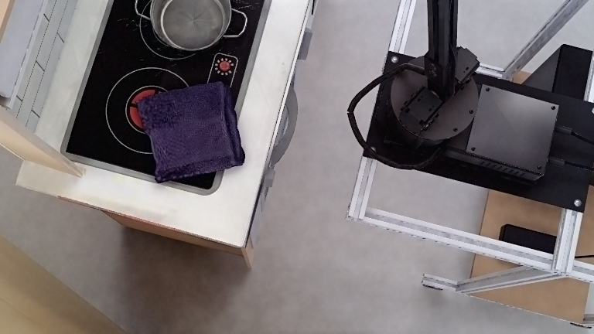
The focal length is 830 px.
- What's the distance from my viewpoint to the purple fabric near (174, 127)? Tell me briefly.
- Approximately 98.9 cm.
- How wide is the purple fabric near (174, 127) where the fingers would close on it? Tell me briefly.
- Maybe 10.6 cm.
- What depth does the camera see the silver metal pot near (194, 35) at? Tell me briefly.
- Maybe 102.3 cm.
